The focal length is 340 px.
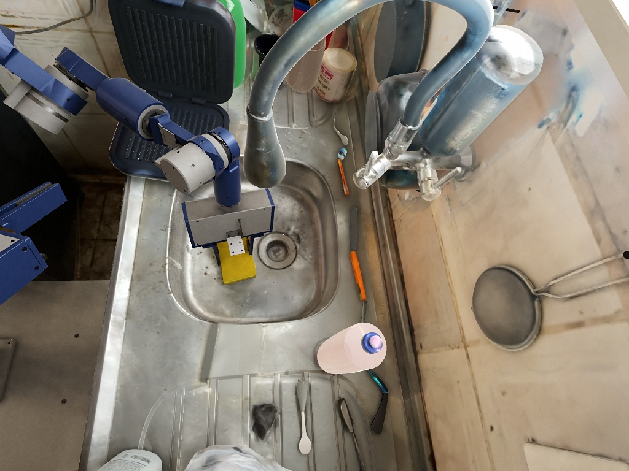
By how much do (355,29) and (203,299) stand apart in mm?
810

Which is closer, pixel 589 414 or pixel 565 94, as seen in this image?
pixel 589 414

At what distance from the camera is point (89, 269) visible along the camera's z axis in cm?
142.2

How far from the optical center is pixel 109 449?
503 mm

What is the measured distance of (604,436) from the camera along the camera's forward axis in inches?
11.50

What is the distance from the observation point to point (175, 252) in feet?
2.245

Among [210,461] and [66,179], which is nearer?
[210,461]

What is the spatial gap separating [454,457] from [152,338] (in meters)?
0.506

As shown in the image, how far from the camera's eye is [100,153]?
150.2cm

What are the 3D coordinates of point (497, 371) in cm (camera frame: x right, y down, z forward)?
(22.3, 16.6, 41.3)

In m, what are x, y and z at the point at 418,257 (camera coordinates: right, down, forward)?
(0.184, 0.040, 0.601)

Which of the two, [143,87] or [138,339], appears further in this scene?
[143,87]

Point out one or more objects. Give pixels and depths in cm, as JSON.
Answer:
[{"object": "dark metal utensil", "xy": [348, 416], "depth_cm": 58.1}, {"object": "faucet", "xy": [493, 48], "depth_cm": 30.3}, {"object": "metal sieve", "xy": [498, 303], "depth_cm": 38.8}, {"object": "cream printed container", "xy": [346, 62], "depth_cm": 79.9}]

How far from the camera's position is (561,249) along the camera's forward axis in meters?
0.333

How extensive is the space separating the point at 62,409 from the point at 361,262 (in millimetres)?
930

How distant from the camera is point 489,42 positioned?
0.305 m

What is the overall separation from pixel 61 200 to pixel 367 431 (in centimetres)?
59.1

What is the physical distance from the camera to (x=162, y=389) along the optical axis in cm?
54.7
